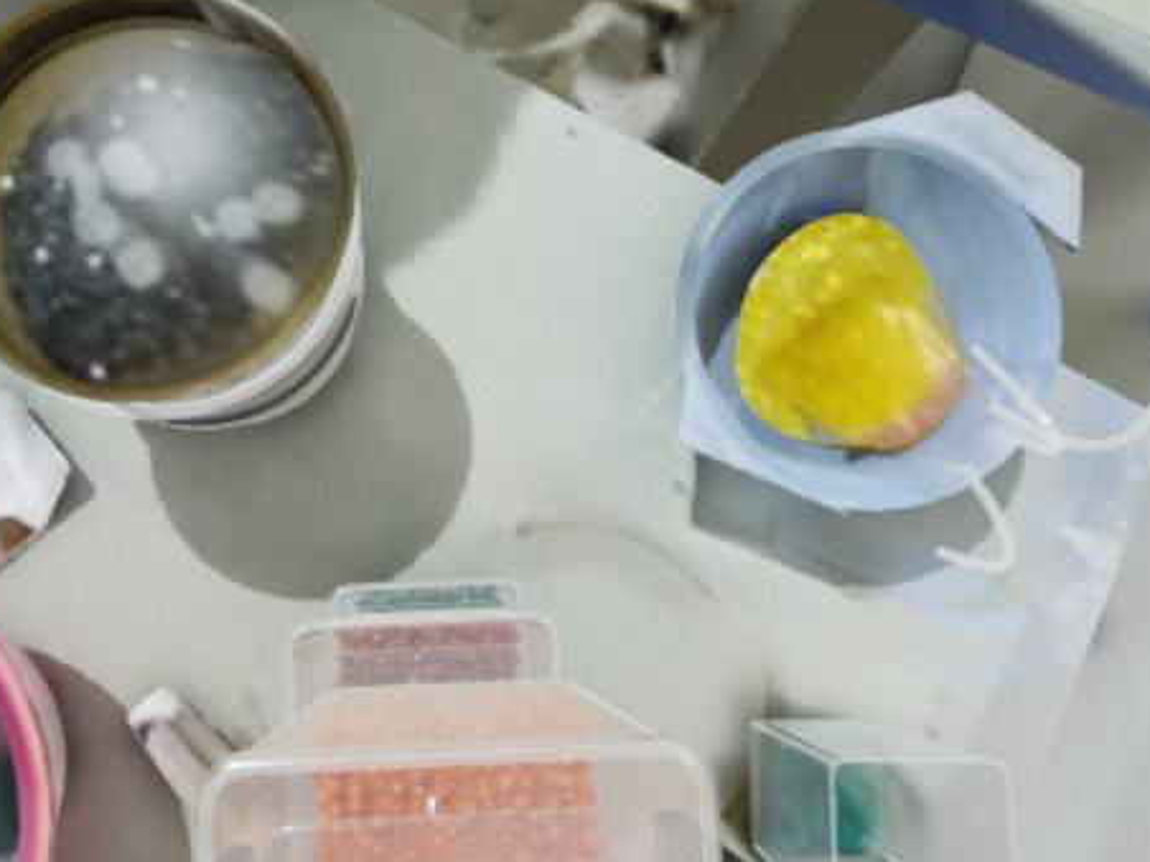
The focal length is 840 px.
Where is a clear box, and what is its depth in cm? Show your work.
Location: (861, 827)
Edge pixels: (750, 835), (1014, 835)
Apparent size = 1014 - 750 = 264 px
Physical size ~ 7.7 cm
Distance = focal length * physical size / apparent size = 840 * 7.7 / 264 = 24.5 cm
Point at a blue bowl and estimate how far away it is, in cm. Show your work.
Location: (935, 179)
Edge pixels: (825, 505), (914, 107)
Apparent size = sqrt((914 - 825)**2 + (505 - 107)**2) = 408 px
Physical size ~ 12.8 cm
Distance = focal length * physical size / apparent size = 840 * 12.8 / 408 = 26.4 cm
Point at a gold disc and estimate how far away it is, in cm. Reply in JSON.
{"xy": [148, 199], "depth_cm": 21.1}
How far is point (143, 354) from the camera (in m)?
0.209
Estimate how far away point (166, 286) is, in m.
0.209
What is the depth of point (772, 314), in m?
0.277
